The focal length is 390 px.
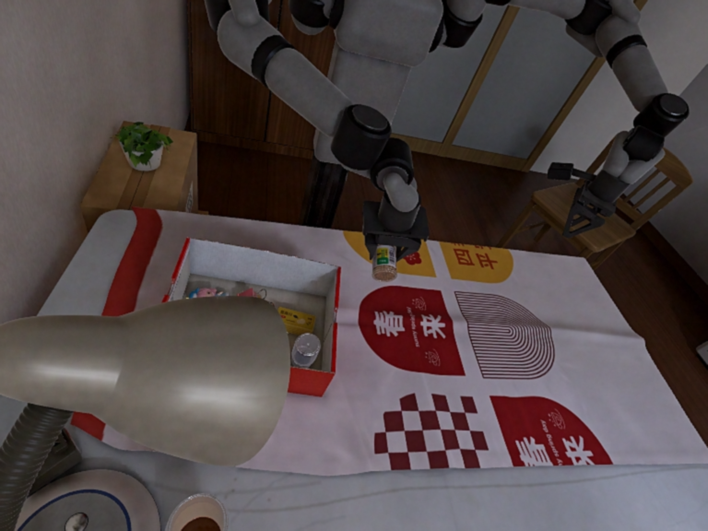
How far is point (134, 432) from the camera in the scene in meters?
0.253

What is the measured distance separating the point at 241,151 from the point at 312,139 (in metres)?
0.422

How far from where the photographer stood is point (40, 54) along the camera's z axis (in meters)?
0.670

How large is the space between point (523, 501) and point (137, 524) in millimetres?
553

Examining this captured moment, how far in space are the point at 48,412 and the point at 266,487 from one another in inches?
15.15

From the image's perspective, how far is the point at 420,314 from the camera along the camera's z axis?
0.820 m

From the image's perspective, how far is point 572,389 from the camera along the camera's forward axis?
0.805 m

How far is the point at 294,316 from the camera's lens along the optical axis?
69.3 cm

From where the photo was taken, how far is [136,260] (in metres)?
0.729

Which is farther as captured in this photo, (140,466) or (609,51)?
(609,51)

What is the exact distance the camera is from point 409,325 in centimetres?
79.4

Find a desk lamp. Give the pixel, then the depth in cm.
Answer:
(229, 394), 26.2 cm

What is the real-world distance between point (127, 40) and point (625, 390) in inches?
60.60

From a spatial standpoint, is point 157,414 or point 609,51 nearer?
point 157,414

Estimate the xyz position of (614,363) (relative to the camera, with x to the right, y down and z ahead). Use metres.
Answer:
(0.588, 0.222, 0.888)

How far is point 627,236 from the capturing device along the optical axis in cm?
194.5

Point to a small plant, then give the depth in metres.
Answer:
(149, 152), 0.923 metres

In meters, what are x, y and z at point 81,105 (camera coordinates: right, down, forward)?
(-0.588, -0.345, 0.850)

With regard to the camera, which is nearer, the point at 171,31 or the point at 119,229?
the point at 119,229

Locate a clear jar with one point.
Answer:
[303,348]
